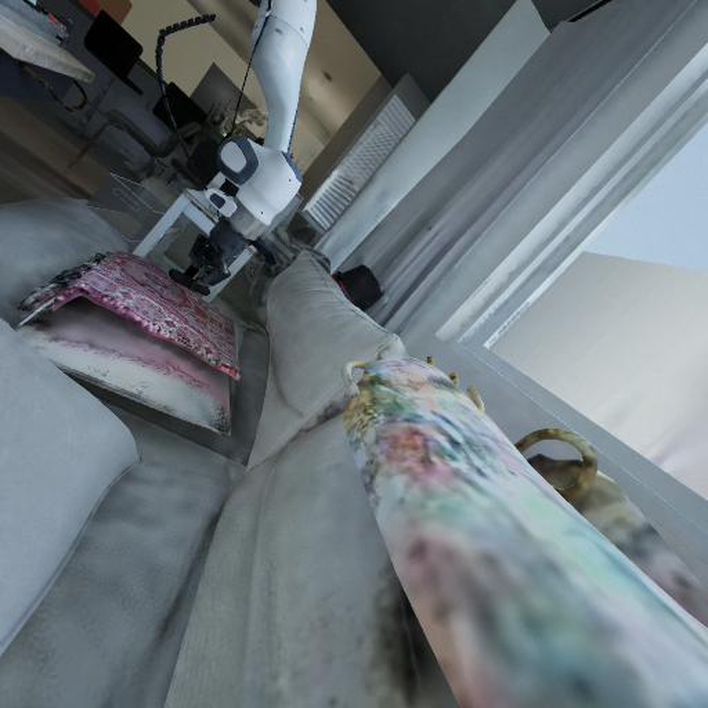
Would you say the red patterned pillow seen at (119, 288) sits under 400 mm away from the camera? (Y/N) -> N
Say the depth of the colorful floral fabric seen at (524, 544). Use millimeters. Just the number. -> 245
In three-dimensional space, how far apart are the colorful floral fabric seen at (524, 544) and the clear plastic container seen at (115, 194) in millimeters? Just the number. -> 1310
